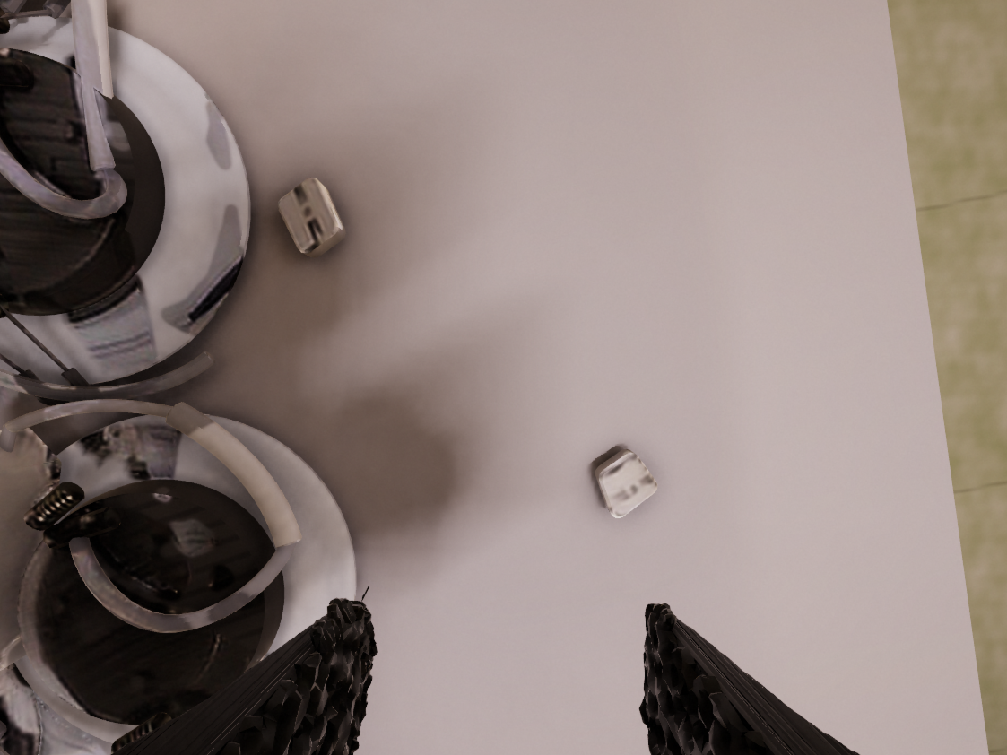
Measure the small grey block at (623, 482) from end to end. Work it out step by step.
True size ≈ 1.9 cm
Edges: (607, 460), (638, 504)
Size in the image = √((638 − 607)² + (504 − 460)²) = 54 px
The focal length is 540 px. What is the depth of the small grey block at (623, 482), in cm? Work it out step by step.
Depth = focal length × true size ÷ size in the image = 540 × 1.9 ÷ 54 = 19.0 cm
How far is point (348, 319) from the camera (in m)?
0.19
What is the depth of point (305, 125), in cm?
18.6
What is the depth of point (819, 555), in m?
0.20
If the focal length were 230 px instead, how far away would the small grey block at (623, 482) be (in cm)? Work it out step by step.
Depth = focal length × true size ÷ size in the image = 230 × 1.9 ÷ 54 = 8.1 cm
